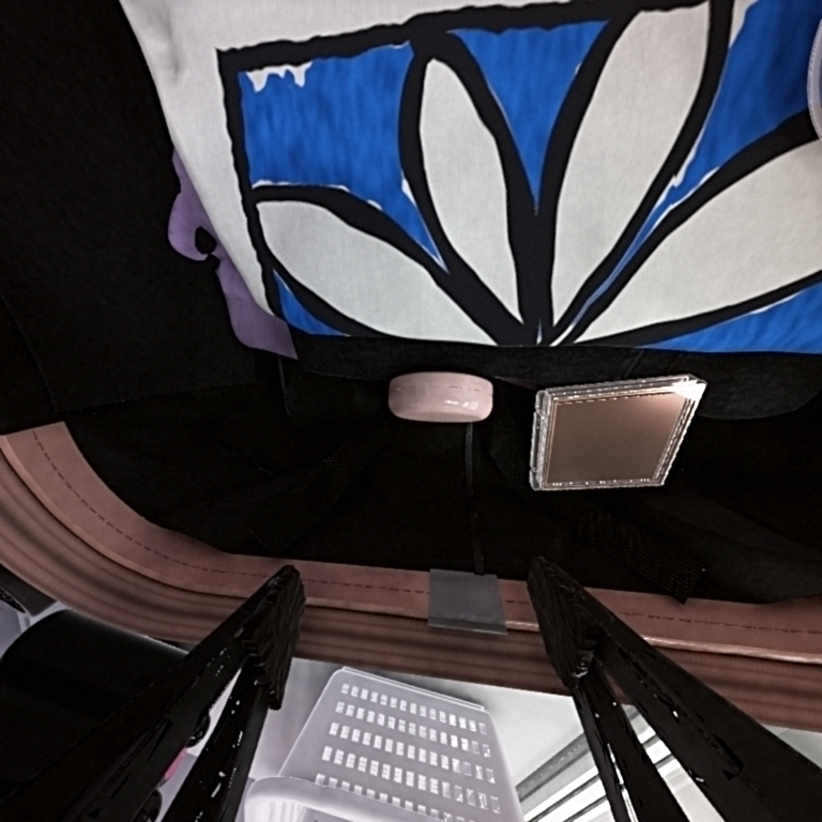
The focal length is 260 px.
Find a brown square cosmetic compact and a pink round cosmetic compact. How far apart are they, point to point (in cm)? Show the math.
Brown square cosmetic compact: at (600, 438), depth: about 13.2 cm
Pink round cosmetic compact: at (406, 402), depth: about 12.5 cm
Difference in the image plane: about 10.1 cm
Depth difference = 13.2 - 12.5 = 0.7 cm
Straight-line distance = sqrt(difference in the image plane^2 + depth difference^2) = sqrt(10.1^2 + 0.7^2) = 10.1 cm
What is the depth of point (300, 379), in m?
0.179
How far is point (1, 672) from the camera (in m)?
0.267
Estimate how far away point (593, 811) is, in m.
0.308
